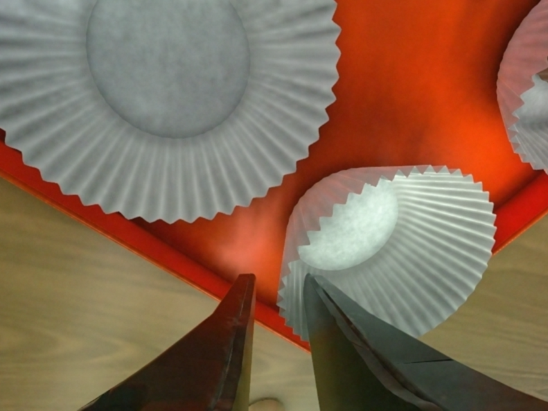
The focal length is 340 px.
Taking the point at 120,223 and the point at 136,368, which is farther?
the point at 136,368

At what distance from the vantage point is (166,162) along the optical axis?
99mm

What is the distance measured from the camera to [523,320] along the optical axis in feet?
0.656

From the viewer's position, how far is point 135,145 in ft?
0.325

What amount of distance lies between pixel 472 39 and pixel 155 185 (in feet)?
0.370

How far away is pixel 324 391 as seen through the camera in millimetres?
88

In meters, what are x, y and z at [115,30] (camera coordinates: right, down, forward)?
(-0.043, -0.047, 0.089)

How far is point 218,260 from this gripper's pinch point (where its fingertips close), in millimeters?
33

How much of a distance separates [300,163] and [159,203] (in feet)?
0.179

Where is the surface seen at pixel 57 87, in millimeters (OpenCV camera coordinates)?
(-54, -29, 81)

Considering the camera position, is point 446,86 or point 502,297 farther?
point 502,297

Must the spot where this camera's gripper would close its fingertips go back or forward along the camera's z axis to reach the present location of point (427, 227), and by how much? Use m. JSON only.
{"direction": "forward", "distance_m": 0.022}

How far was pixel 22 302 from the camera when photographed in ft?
0.403

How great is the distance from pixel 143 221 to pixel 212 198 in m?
0.041

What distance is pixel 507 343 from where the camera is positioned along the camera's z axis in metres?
0.208

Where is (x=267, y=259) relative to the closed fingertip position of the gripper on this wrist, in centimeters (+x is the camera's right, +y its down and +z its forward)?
(-0.4, 0.1, 2.8)

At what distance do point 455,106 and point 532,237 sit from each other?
0.290ft

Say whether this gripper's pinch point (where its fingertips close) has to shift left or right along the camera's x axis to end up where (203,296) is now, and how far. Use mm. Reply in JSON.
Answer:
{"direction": "left", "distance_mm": 31}

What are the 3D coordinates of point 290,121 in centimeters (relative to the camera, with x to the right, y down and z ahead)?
(0.4, -2.3, 9.3)

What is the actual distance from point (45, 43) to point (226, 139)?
1.99 inches

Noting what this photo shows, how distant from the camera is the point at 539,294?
192 millimetres

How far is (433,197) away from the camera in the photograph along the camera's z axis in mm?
124

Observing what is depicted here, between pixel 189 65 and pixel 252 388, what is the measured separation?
15.7 cm

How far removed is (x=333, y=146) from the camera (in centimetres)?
12.2

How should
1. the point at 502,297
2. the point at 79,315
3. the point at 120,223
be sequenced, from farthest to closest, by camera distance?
the point at 502,297 → the point at 79,315 → the point at 120,223

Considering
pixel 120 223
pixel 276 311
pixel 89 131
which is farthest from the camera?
pixel 276 311
